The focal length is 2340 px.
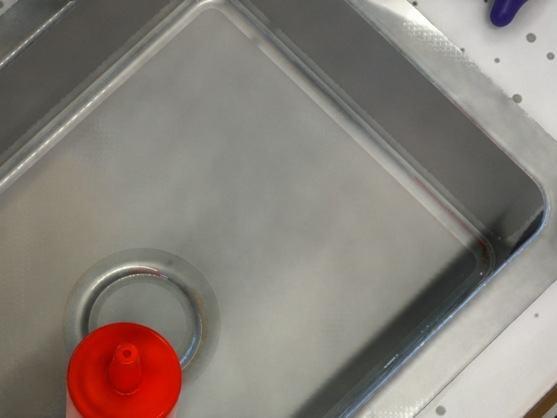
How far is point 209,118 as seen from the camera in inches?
32.45

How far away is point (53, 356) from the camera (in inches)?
31.42

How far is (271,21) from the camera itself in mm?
822

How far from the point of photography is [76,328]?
0.801 m

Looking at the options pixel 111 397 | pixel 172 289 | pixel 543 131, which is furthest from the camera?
pixel 172 289

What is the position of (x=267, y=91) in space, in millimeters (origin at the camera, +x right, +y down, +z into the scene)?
(-4, -41, 828)

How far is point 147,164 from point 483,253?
4.76 inches

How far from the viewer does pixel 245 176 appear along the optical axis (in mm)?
819

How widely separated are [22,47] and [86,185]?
77 millimetres

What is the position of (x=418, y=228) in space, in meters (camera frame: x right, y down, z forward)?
(0.049, 0.007, 0.815)

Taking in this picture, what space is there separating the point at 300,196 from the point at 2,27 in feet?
0.414

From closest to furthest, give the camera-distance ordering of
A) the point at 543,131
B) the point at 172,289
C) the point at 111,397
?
the point at 111,397 → the point at 543,131 → the point at 172,289

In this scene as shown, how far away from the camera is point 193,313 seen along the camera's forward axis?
31.74 inches

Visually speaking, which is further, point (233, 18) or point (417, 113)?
point (233, 18)

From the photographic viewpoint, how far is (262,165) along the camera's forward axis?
82.0 centimetres

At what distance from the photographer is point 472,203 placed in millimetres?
799

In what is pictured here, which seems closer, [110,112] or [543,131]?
[543,131]

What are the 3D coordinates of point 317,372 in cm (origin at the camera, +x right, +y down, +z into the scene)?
(1.3, 5.6, 80.0)

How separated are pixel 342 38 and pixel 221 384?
0.124 meters

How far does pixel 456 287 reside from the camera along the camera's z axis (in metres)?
0.810

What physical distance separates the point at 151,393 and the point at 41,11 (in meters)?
0.136

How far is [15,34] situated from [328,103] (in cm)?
12.6
